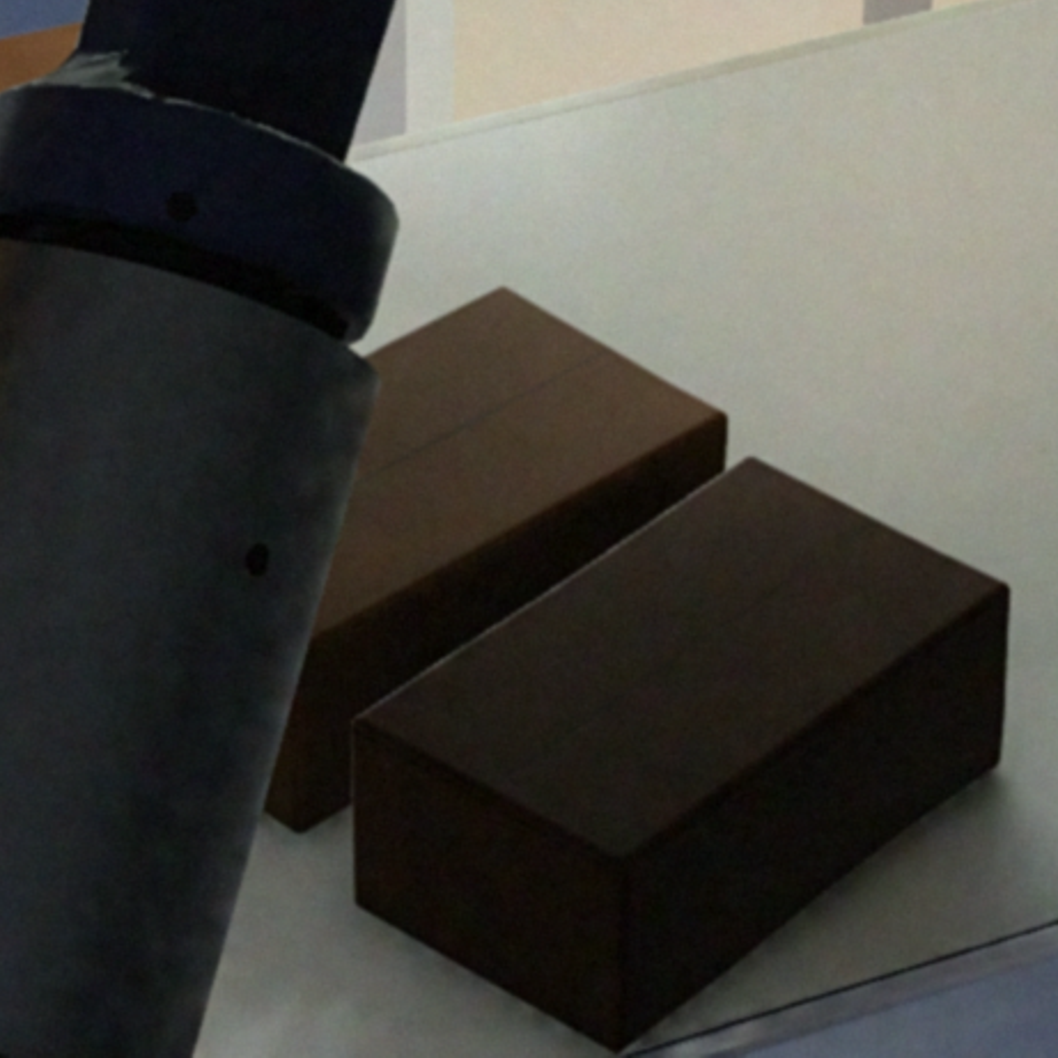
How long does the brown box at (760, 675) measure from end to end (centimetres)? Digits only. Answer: 16
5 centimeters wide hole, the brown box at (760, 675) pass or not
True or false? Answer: False
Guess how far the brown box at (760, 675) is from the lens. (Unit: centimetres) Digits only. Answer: 143
